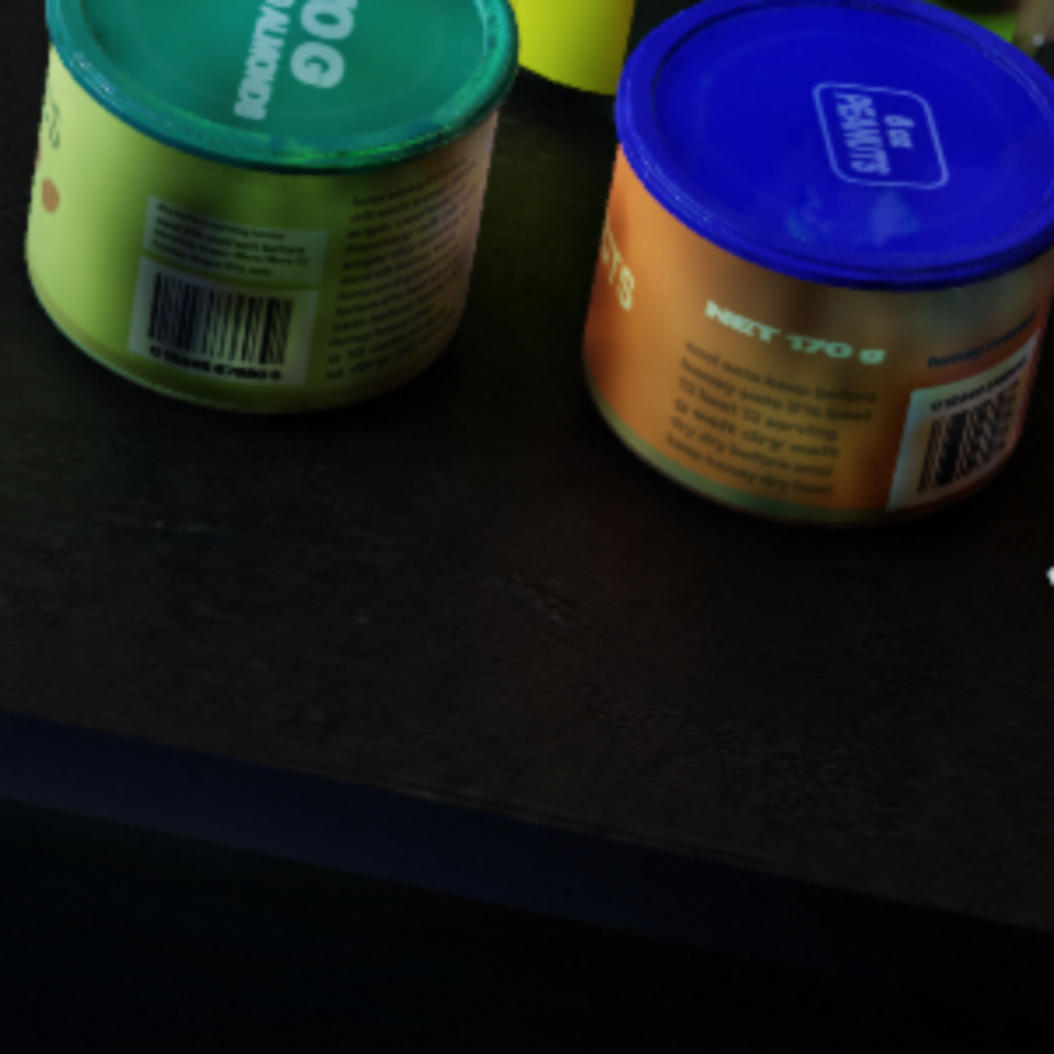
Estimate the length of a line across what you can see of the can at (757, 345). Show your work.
Physical span ≈ 8.3 cm
Endpoints: (589, 313), (1028, 399)
Span in pixels = sqrt((1028 - 589)^2 + (399 - 313)^2) = 447 px
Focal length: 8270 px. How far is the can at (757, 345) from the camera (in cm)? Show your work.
Distance = focal length * physical span / span in pixels = 8270 * 8.3 / 447 = 153.6 cm
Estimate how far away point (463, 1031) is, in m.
1.508
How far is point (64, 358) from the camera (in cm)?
154.4
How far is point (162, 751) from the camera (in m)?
1.465
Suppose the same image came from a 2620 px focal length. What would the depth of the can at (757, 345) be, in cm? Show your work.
Distance = focal length * physical span / span in pixels = 2620 * 8.3 / 447 = 48.6 cm
